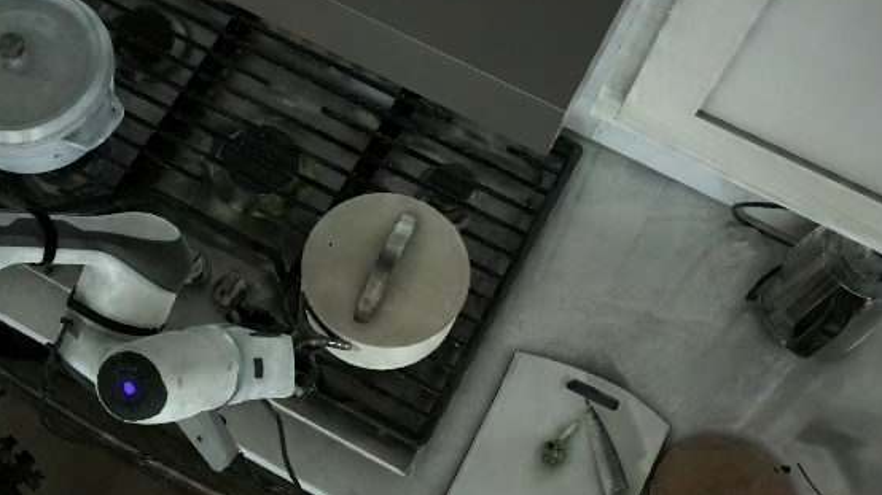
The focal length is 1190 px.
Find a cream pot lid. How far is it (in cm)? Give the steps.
Position in the image: (392, 271)
Edge pixels: (301, 270), (469, 270)
Size in pixels = 469 - 301 = 168 px
Actual size ≈ 20.2 cm
Distance = focal length * actual size / size in pixels = 1190 * 20.2 / 168 = 143.1 cm
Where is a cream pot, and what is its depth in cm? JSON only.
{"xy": [323, 335], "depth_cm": 143.7}
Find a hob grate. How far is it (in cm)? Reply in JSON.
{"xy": [570, 161], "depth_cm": 160.7}
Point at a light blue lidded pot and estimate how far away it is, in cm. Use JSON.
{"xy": [56, 155], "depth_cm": 153.3}
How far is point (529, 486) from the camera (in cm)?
148.6
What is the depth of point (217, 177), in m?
1.65
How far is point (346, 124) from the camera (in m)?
1.63
